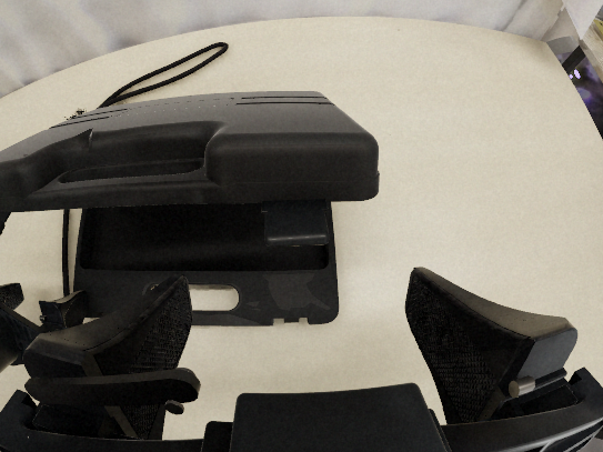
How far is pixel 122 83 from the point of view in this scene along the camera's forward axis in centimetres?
37.0

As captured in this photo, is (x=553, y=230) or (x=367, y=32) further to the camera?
(x=367, y=32)

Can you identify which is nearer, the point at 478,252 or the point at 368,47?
the point at 478,252

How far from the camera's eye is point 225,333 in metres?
0.290

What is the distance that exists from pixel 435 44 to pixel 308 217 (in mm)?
473

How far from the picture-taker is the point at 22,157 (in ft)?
0.412

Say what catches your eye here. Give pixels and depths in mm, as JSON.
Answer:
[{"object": "black case", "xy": [261, 189], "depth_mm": 136}, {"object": "black cord", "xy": [64, 258], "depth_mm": 290}]

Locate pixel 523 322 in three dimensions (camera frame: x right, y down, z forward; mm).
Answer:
(59, 26, 66)

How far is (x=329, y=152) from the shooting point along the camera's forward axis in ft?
0.429

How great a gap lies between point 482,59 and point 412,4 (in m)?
0.155

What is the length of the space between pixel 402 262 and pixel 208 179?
9.65 inches

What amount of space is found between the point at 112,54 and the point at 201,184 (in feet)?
1.465

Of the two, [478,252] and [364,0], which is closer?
[478,252]

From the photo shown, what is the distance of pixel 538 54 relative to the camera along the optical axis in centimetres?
45.7

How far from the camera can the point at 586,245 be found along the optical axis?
33.9 cm

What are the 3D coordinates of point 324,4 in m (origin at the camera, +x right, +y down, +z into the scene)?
(0.037, -0.346, 0.402)

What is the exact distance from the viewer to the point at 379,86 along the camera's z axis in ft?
1.266

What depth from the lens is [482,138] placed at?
1.227 feet
